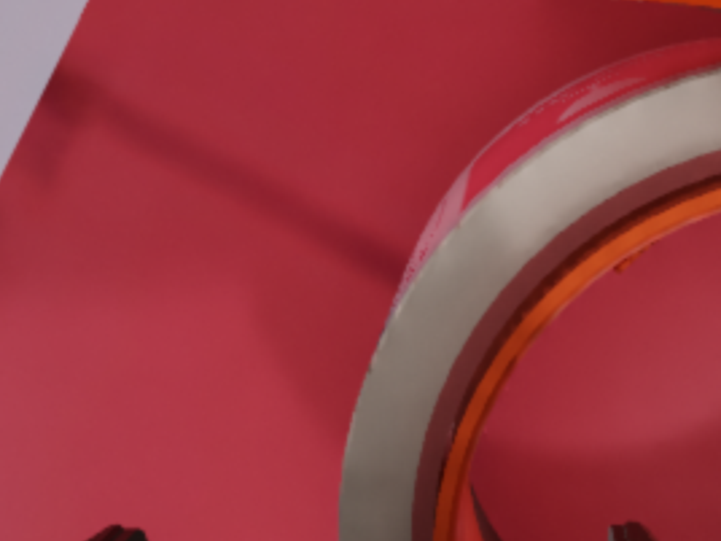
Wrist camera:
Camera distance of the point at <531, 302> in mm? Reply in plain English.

The point at <531, 302> sits 125 mm from the camera.

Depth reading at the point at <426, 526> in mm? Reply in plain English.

In camera coordinates, the point at <426, 526> has a depth of 130 mm.

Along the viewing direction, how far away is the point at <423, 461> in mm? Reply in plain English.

Along the camera's viewing axis, the point at <423, 461> is 129 mm out.

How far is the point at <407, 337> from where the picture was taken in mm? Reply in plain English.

The estimated depth of the point at <407, 337> from the camera is 127 mm.

